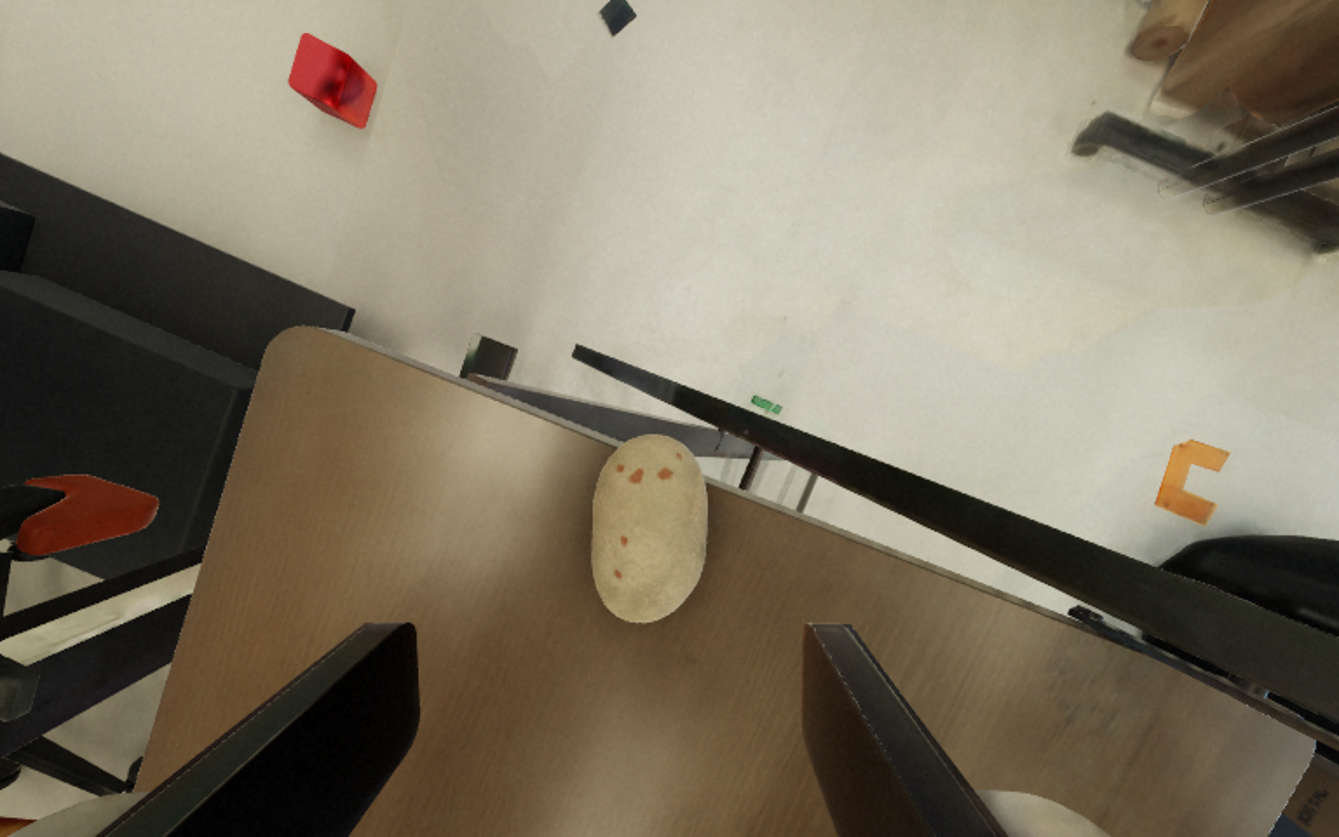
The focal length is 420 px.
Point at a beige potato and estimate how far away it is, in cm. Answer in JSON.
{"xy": [656, 534], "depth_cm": 12.6}
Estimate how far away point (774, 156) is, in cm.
81.8
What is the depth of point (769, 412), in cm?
86.5
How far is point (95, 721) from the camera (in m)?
0.95
